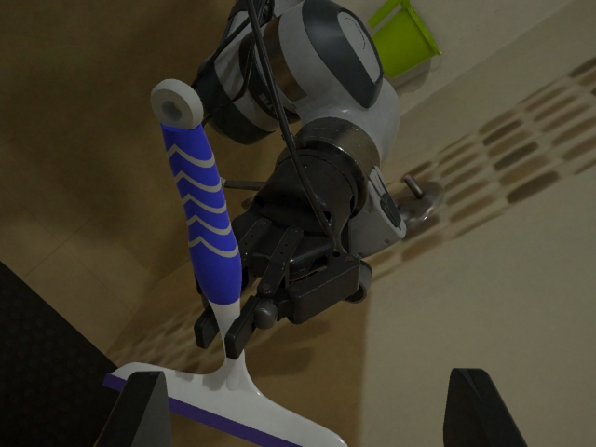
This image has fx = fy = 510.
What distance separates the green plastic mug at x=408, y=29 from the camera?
Estimated at 102.9 cm.

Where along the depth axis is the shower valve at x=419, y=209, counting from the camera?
Its depth is about 74.2 cm.

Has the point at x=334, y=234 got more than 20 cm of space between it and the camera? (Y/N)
Y

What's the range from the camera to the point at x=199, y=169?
Around 23.1 cm.

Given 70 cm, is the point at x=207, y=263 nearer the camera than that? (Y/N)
Y

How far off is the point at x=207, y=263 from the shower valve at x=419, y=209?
Just about 52.1 cm.

